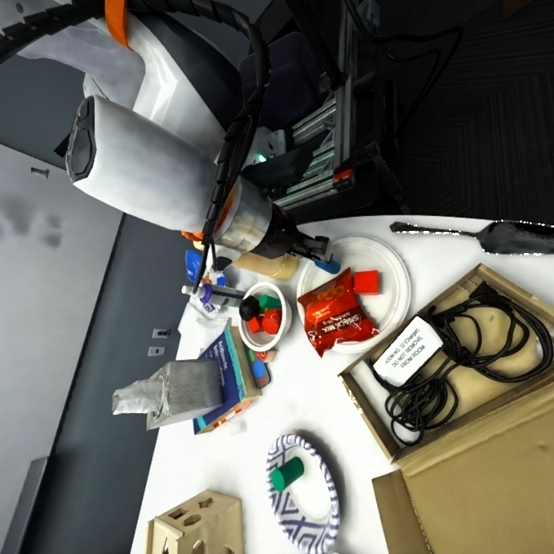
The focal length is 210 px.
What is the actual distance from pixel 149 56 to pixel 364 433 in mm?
553

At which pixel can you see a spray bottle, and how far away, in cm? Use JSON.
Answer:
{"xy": [219, 299], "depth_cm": 53.1}

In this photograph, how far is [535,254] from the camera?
25.9cm

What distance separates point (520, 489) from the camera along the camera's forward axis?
0.192 metres

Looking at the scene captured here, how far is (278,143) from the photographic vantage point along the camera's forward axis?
0.574 meters

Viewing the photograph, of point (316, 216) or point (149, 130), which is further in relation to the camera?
point (316, 216)

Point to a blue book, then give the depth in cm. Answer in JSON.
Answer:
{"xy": [228, 347], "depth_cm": 56.9}

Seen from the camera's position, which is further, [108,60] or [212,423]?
[212,423]

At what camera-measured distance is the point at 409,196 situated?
1.103 m

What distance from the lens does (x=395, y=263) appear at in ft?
1.159

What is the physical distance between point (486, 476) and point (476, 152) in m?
1.287

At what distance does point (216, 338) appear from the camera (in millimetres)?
633

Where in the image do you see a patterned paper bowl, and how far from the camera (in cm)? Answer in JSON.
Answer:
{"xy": [309, 508], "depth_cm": 38.7}

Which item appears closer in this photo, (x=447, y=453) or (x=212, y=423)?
(x=447, y=453)

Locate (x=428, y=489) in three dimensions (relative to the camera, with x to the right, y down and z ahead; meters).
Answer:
(0.171, 0.236, 0.244)

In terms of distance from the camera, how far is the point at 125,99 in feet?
1.112

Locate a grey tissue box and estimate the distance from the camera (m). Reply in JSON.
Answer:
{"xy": [201, 380], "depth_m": 0.520}

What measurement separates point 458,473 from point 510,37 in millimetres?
1770

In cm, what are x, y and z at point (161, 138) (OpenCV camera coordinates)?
(-9.4, -11.4, 16.9)

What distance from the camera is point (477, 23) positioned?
3.408 ft

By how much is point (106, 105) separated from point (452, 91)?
163.4 cm
